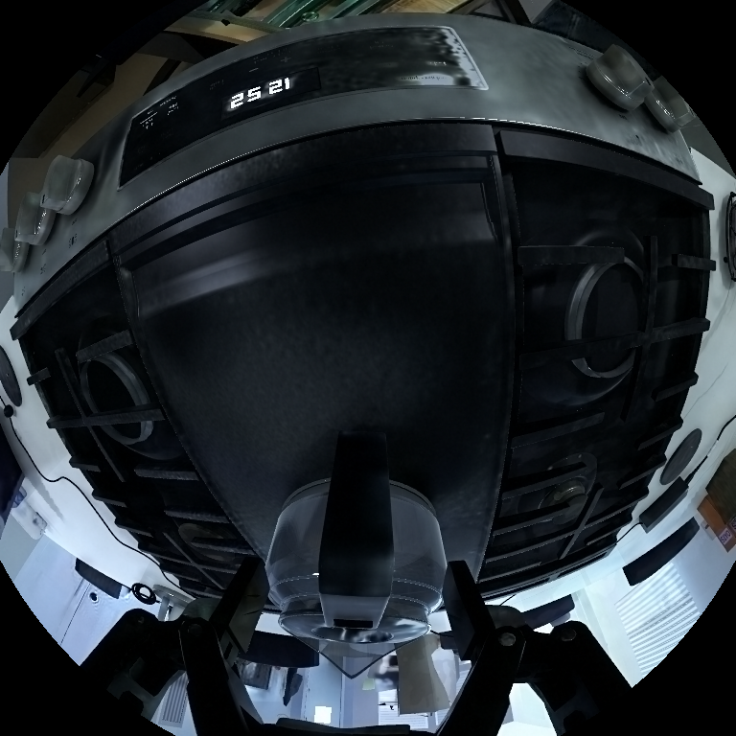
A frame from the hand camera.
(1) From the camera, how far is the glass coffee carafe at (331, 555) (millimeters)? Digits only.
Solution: 83
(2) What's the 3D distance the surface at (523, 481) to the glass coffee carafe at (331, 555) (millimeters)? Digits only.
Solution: 182
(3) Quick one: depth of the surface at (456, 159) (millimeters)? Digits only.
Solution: 108
